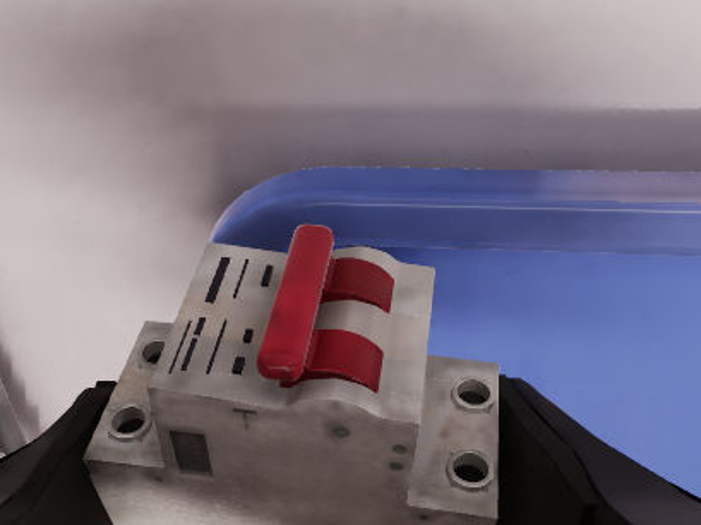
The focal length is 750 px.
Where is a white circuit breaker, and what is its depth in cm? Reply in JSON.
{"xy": [319, 393], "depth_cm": 11.3}
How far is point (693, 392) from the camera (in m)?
0.24
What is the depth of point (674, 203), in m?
0.16
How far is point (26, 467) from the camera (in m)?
0.13
